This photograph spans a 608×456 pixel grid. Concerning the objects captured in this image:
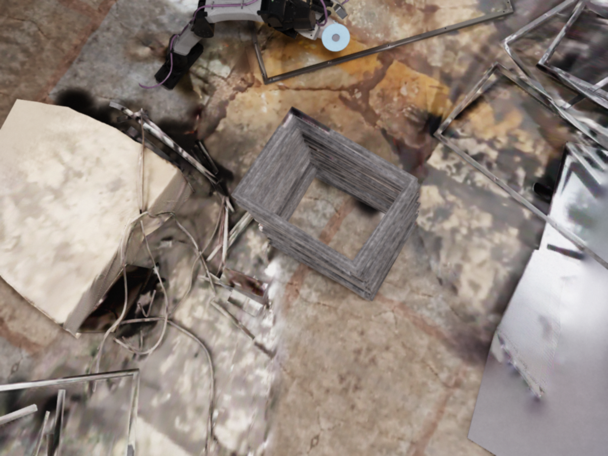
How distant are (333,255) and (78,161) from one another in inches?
42.73

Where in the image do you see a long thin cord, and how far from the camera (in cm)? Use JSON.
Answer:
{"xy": [208, 355], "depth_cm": 255.6}

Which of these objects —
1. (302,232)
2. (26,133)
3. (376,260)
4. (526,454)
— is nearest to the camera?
(302,232)

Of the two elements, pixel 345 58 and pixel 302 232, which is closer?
pixel 302 232

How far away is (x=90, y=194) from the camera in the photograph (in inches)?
102.35

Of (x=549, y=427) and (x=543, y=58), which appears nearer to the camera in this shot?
(x=549, y=427)

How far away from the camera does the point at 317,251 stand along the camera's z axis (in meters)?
2.06

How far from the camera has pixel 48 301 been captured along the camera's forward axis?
99.42 inches

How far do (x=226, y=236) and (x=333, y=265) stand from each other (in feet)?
1.62

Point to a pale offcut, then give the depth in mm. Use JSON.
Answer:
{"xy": [251, 308], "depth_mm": 2556}

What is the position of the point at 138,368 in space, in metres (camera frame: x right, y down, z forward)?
(-0.523, 0.446, 2.488)

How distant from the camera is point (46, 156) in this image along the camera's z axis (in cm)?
265.4

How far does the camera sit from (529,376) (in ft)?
7.89

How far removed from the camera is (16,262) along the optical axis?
257.1cm

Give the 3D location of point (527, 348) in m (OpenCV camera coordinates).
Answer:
(0.689, 0.372, 2.425)

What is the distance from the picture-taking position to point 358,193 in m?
2.58

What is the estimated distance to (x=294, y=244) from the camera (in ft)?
7.89

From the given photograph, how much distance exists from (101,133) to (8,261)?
1.710ft

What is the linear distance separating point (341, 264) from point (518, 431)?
0.83 m
